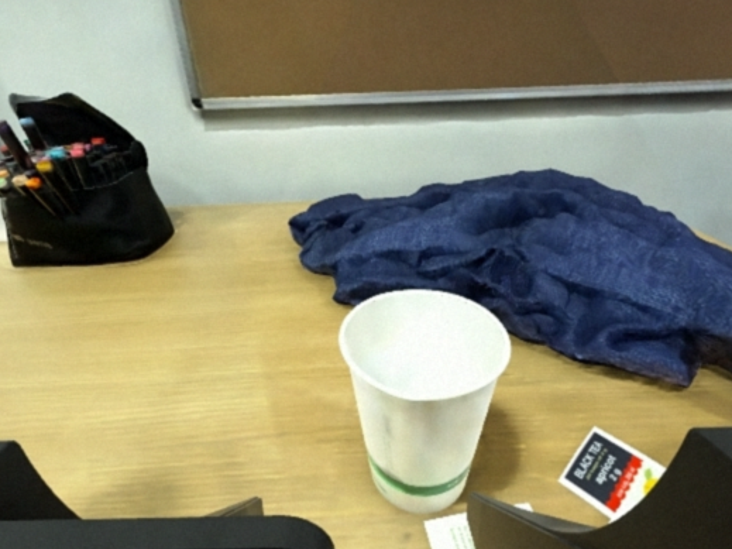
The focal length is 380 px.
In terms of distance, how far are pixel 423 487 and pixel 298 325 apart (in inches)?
8.64

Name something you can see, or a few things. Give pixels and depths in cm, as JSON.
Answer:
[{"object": "tea packet", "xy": [617, 467], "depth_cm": 24.5}, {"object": "white paper cup", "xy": [398, 359], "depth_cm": 25.9}]

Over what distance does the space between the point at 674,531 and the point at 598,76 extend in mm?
839

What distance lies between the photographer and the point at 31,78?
2.260ft

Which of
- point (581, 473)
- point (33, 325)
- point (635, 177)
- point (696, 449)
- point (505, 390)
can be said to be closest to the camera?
point (696, 449)

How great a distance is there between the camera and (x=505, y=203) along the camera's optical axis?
0.394 meters

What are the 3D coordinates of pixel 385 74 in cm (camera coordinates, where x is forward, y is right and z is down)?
(67.6, 3.8, -36.4)

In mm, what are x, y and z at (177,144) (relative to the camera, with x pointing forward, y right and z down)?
(747, -369, -258)

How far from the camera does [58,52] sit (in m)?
0.669

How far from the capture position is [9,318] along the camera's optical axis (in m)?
0.428

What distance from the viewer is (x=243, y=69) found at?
26.42 inches

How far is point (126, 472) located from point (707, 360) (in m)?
0.445

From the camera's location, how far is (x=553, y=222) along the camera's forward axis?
39.8 cm

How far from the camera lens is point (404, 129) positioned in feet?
2.413

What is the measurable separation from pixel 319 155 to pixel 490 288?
0.518m

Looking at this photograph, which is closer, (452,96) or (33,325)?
(33,325)

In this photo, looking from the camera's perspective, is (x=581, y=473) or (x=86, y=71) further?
(x=86, y=71)

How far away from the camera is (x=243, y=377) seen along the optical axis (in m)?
0.333
